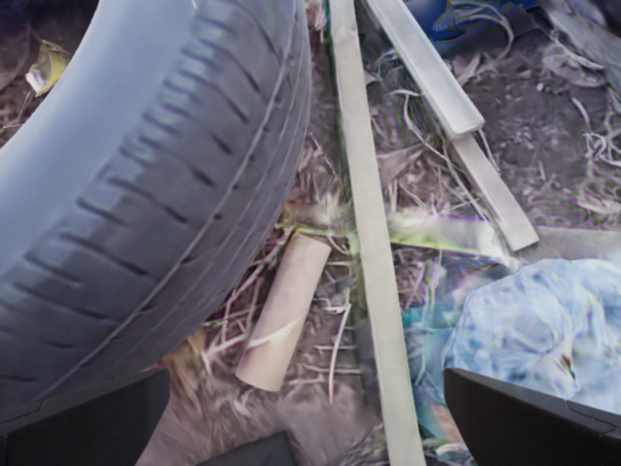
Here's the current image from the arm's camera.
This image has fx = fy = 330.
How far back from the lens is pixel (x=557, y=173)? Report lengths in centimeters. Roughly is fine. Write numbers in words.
thirty centimetres
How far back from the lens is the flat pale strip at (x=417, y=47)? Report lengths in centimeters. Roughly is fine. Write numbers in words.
thirty-two centimetres
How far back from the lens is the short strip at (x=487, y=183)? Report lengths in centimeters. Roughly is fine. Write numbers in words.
thirty centimetres
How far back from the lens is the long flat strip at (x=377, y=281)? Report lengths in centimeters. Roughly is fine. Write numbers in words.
twenty-eight centimetres
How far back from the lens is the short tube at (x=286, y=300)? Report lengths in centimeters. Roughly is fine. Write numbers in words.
twenty-seven centimetres
